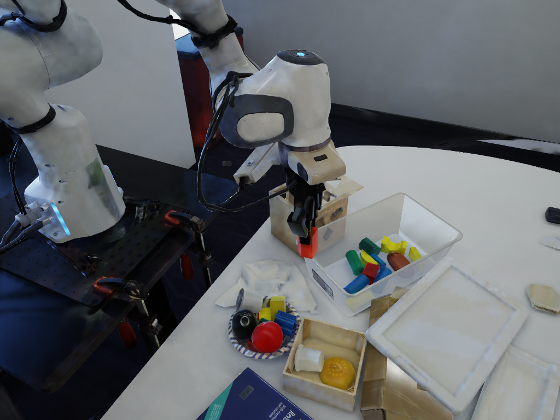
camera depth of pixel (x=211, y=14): 24.0 inches.
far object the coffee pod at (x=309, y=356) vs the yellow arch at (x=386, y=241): The yellow arch.
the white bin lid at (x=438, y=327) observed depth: 32.8 inches.
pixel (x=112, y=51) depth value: 72.4 inches.
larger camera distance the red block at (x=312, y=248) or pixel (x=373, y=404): The red block at (x=312, y=248).
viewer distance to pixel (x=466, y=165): 53.9 inches.
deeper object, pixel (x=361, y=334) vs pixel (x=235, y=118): Pixel (x=361, y=334).
